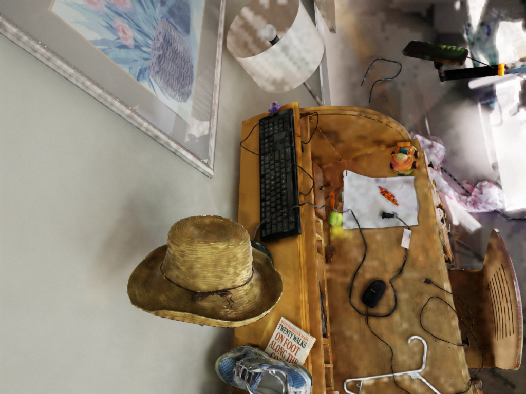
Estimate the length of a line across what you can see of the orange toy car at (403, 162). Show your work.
Actual span ~ 12.9 cm
Edges: (402, 175), (407, 141)
Span in the image = sqrt((407 - 402)**2 + (175 - 141)**2) = 34 px
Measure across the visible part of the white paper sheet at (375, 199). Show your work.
Actual span ~ 27.3 cm
Edges: (343, 199), (417, 199)
Span in the image = 417 - 343 = 74 px
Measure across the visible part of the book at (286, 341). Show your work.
Actual span ~ 10.8 cm
Edges: (272, 334), (309, 353)
Span in the image = sqrt((309 - 272)**2 + (353 - 334)**2) = 42 px
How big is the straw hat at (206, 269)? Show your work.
Actual span ~ 31.2 cm
Edges: (143, 258), (282, 283)
Span in the image = sqrt((282 - 143)**2 + (283 - 258)**2) = 141 px
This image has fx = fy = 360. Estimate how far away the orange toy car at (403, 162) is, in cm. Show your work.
Distance = focal length * actual span / span in the image = 360 * 12.9 / 34 = 136.6 cm
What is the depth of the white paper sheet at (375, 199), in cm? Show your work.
Distance = focal length * actual span / span in the image = 360 * 27.3 / 74 = 132.8 cm
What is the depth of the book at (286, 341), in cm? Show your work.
Distance = focal length * actual span / span in the image = 360 * 10.8 / 42 = 92.6 cm
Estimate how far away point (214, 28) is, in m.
1.416
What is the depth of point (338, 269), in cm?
140.0
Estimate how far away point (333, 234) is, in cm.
146.7
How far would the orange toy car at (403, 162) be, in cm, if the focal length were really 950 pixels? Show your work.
Distance = focal length * actual span / span in the image = 950 * 12.9 / 34 = 360.4 cm
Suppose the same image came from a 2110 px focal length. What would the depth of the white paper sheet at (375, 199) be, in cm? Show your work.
Distance = focal length * actual span / span in the image = 2110 * 27.3 / 74 = 778.4 cm
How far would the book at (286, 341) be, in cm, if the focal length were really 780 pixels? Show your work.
Distance = focal length * actual span / span in the image = 780 * 10.8 / 42 = 200.6 cm
